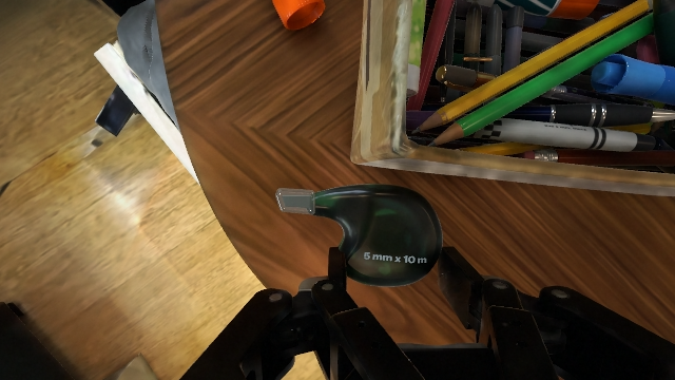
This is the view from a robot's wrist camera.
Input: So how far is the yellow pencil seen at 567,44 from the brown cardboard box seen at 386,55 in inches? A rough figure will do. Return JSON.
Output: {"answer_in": 4}
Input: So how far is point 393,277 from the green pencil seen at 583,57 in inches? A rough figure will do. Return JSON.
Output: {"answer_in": 5}
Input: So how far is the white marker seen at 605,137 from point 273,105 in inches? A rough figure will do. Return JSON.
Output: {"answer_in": 7}
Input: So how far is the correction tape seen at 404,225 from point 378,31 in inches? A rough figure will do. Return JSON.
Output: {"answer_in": 3}
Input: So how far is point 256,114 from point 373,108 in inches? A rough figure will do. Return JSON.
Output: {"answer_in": 4}
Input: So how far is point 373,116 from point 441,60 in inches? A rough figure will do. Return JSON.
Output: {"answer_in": 3}
